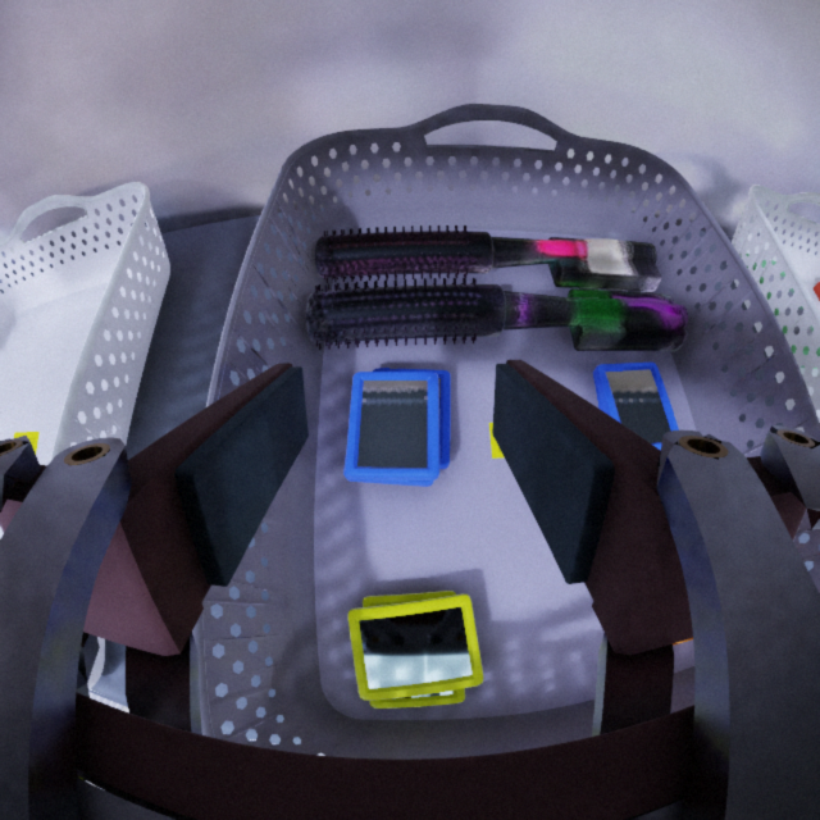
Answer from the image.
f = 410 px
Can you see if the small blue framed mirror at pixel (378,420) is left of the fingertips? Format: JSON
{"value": true}
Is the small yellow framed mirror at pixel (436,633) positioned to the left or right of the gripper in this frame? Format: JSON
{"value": "right"}
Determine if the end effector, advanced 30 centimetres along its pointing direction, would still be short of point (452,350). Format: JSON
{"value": false}
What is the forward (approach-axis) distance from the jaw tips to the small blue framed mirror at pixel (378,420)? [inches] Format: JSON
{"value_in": 2.9}
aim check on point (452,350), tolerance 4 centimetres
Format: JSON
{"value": true}
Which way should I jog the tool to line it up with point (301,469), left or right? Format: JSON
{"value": "left"}
